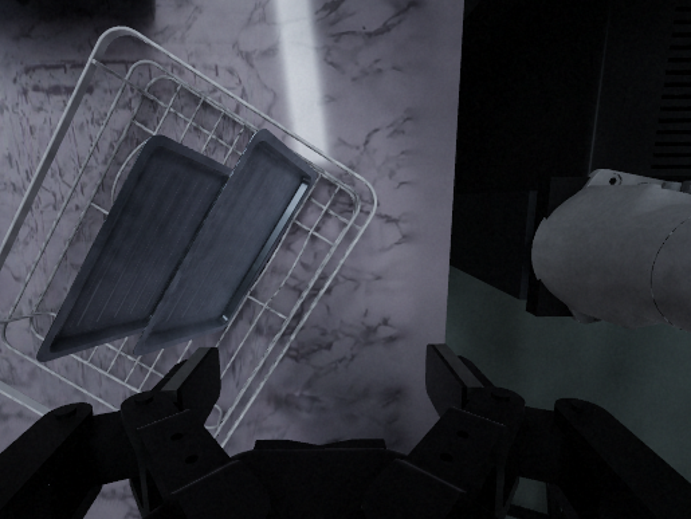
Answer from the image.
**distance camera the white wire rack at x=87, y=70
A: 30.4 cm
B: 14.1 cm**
A

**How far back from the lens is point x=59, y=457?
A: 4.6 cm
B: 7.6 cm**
B

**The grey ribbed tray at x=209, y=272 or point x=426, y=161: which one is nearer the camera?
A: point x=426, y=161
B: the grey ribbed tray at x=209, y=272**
B

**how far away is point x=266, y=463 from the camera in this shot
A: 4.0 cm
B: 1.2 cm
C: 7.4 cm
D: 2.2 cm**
C

